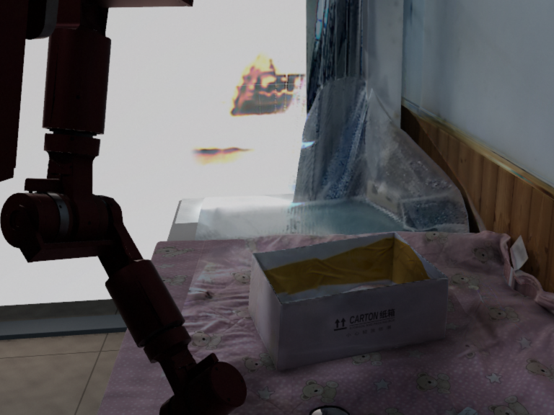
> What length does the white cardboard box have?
I make the white cardboard box about 377 mm.
